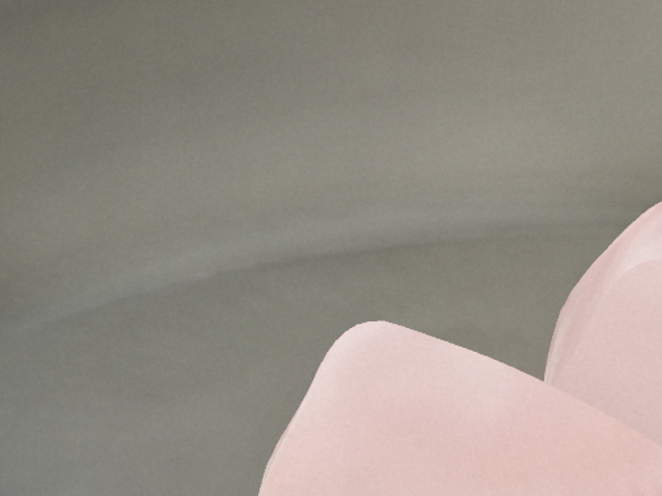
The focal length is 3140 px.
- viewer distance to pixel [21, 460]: 48.3 cm
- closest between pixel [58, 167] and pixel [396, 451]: pixel [396, 451]
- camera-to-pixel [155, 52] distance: 56.7 cm
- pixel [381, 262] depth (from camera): 55.0 cm
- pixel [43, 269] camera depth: 54.3 cm
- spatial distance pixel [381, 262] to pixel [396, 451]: 14.7 cm
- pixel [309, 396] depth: 41.8 cm
